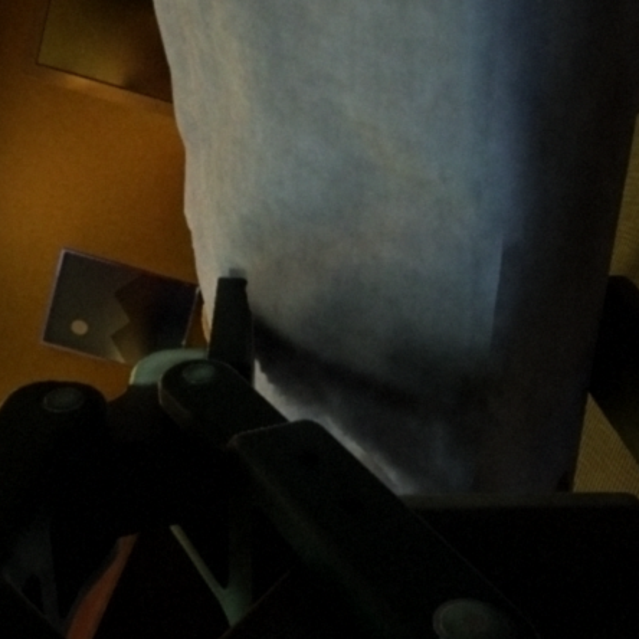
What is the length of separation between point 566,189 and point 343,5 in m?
0.034

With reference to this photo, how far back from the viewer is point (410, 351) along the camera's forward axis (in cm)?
11.1

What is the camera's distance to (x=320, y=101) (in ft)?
0.344

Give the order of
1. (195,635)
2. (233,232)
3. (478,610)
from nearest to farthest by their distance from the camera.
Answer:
(478,610) < (233,232) < (195,635)

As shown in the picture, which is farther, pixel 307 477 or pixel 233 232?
pixel 233 232

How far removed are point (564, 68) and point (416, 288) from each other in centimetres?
3.1

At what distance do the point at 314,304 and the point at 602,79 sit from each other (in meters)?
0.049

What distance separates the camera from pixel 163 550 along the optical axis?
1.706 feet

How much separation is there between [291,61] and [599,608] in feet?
0.238

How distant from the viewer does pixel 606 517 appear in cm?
9.6

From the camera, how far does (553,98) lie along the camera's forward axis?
0.296ft

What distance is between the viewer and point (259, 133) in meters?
0.119

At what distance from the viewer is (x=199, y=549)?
0.387 feet

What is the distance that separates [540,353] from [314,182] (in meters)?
0.039

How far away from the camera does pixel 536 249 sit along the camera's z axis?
0.101 metres

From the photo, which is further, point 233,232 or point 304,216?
point 233,232

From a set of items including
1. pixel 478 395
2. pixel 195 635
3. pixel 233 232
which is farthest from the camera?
pixel 195 635

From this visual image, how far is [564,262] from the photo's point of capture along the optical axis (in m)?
0.108

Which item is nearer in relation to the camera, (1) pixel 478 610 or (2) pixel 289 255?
(1) pixel 478 610

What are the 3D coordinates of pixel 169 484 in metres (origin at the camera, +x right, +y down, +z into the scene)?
(-0.022, 0.024, 0.121)

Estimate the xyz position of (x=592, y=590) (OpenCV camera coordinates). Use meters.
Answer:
(0.028, 0.028, 0.085)

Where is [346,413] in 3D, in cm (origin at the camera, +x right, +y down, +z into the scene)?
(0.4, 1.5, 13.2)
